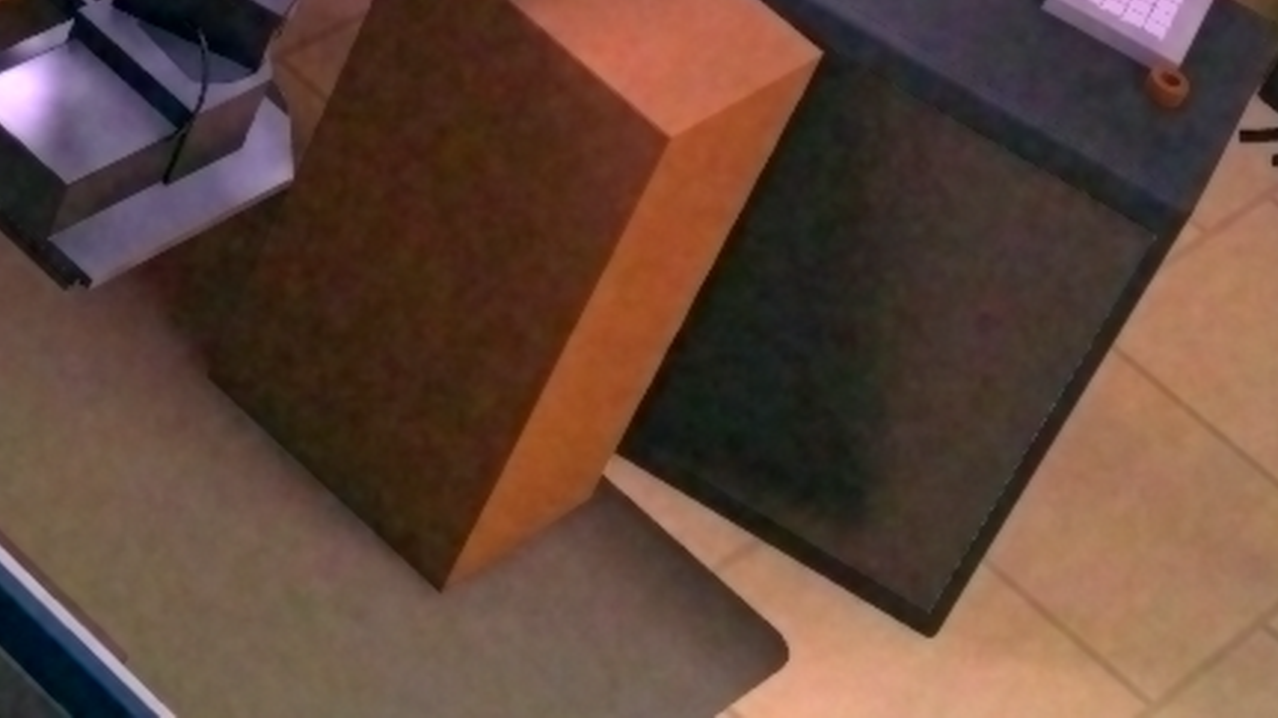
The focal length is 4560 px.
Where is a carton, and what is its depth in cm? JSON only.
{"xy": [404, 250], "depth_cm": 352.6}
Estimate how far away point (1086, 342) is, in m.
3.55
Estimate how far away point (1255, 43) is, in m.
3.66
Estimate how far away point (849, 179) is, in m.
3.58
